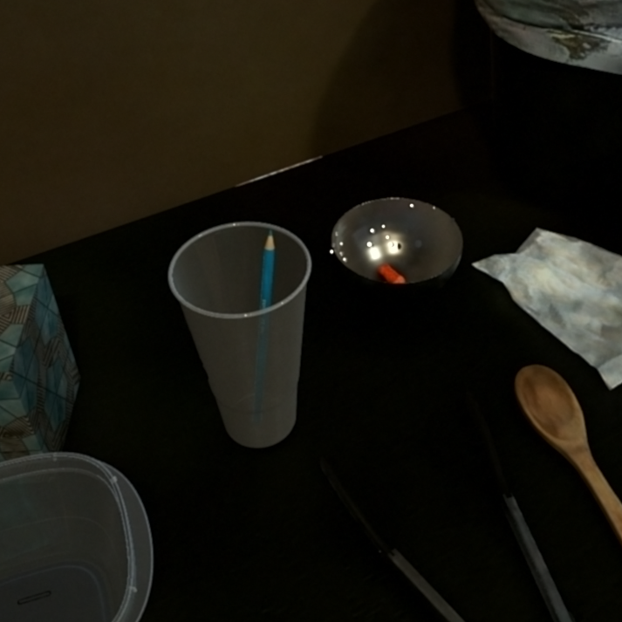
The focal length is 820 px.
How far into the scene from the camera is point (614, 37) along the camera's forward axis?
26.57 inches

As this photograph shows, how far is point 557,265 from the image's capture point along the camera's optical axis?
0.805 metres

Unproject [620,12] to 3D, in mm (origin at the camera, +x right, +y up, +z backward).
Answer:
(258, 248, -660)

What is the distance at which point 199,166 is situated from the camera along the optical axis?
2.938 ft

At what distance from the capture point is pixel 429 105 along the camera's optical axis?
1003 mm

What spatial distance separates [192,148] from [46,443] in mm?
367

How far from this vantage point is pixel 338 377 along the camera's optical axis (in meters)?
0.722

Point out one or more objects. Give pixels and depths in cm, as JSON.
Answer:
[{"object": "crumpled whitish sheet", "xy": [586, 294], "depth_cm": 77.0}, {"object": "tall plastic cup", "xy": [257, 350], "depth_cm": 57.0}, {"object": "silver metal bowl", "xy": [376, 242], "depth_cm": 81.5}, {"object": "wooden spoon", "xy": [532, 396], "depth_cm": 68.4}]

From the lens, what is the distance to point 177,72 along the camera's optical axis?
81.2 cm

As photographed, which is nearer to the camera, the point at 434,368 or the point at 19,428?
the point at 19,428

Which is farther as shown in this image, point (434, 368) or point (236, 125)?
point (236, 125)

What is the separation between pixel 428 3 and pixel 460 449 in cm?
51.8

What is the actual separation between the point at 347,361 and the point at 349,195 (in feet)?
0.798

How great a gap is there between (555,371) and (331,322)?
0.678 ft

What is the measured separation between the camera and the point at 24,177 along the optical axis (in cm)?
80.7

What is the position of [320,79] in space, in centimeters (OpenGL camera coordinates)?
(1.1, 25.6, -89.9)

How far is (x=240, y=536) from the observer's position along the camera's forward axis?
0.619 meters

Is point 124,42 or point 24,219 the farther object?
point 24,219
